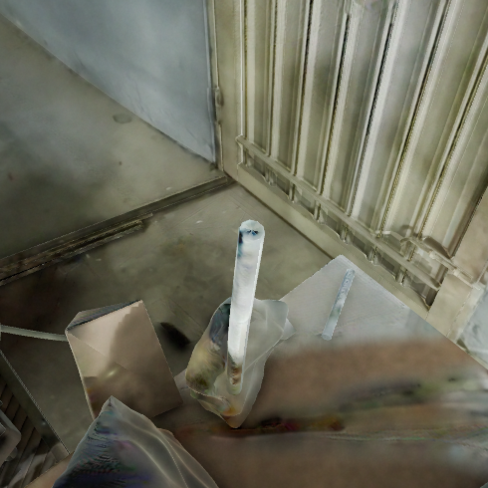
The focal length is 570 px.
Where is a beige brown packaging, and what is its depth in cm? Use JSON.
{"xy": [115, 332], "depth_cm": 30.2}
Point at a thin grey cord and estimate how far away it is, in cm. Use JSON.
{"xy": [57, 337], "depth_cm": 80.6}
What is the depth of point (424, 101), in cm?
128.0
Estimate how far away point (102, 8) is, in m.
1.935
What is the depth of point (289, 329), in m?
0.413
